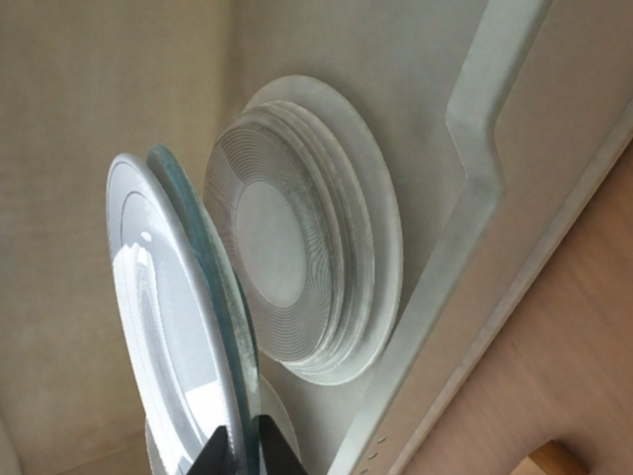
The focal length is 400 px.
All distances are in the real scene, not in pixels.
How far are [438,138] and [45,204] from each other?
279 mm

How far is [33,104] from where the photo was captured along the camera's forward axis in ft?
0.829

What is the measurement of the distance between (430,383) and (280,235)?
0.120 metres

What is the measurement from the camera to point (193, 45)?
0.300 m

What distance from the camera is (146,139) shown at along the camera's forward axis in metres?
0.311

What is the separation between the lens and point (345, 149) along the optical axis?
0.227 m

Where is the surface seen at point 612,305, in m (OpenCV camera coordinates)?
(0.101, 0.025, 0.159)

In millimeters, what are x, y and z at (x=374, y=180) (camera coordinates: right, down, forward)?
(26, -27, 208)

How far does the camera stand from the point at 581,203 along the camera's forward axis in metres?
0.158

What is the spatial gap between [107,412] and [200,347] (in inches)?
16.28

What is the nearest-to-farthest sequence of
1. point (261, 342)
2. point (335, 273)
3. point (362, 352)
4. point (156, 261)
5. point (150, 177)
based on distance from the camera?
point (150, 177)
point (156, 261)
point (335, 273)
point (362, 352)
point (261, 342)

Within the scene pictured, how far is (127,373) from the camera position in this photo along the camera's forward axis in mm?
427

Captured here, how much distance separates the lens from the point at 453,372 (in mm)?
204

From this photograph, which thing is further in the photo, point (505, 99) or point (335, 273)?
point (335, 273)

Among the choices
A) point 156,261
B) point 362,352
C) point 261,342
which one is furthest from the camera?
point 261,342

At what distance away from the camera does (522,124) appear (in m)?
0.116

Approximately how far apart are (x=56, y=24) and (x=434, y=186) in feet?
0.808

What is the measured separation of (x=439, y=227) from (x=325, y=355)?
0.323ft

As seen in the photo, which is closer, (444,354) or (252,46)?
(444,354)

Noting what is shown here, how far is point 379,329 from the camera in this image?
0.217 m

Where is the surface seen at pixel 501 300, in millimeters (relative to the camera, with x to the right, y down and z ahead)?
(74, 28, 181)

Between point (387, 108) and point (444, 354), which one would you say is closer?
point (444, 354)

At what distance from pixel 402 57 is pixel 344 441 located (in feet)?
0.629
